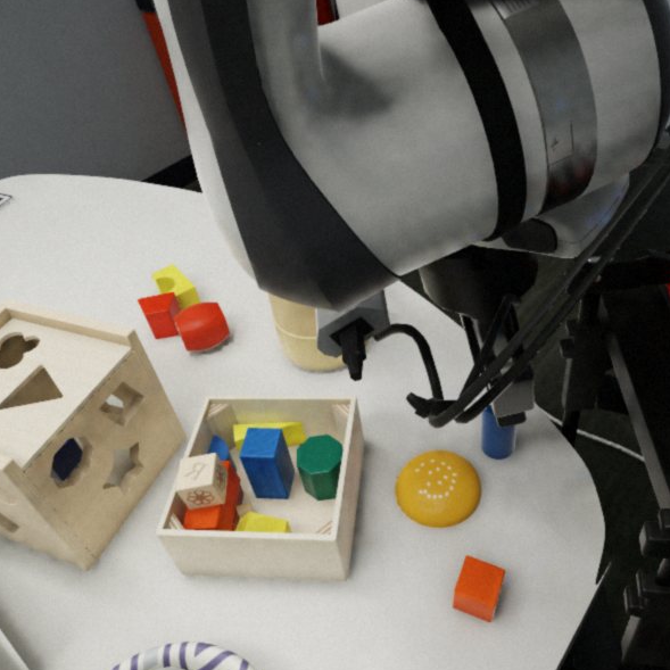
Nearer to camera: the spot at (77, 221), or the orange block at (477, 598)?

The orange block at (477, 598)

How much farther into the scene does the toy burger bun at (455, 491) lie than the spot at (367, 218) in centimetres?

Approx. 29.8 cm

Next, the distance between the spot at (269, 385) and the wooden shape sorter cube at (52, 375). I need it in centimetres.

Approx. 20.6 cm

Measure the blue block at (266, 451) to the orange block at (477, 598), straight line. I need it in centimetres.

Approx. 18.8 cm

The blue block at (266, 451) — depth in centimetres?

Approx. 49.8 cm

Along the viewing direction, how far away is the wooden shape sorter cube at (52, 375) in centimetres?

Approx. 49.9 cm

